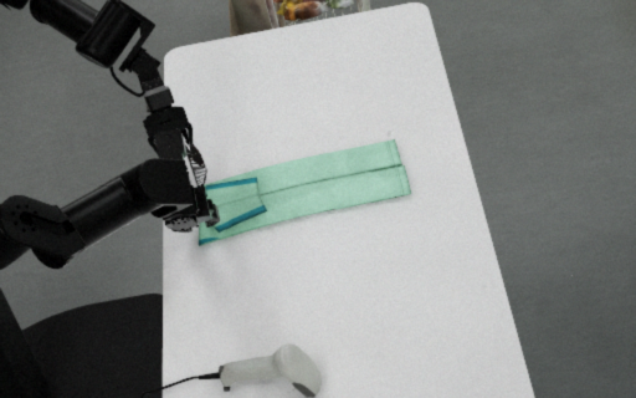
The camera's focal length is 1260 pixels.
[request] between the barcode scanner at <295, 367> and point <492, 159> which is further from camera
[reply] Point <492, 159>, it's more distant.
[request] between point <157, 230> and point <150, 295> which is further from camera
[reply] Point <157, 230>, it's more distant.
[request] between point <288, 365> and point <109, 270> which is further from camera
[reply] Point <109, 270>, it's more distant.
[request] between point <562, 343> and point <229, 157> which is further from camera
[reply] Point <562, 343>, it's more distant.
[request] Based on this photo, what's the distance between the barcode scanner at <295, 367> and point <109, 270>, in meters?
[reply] They're about 1.52m apart.
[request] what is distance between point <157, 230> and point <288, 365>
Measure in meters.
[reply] About 1.57m.
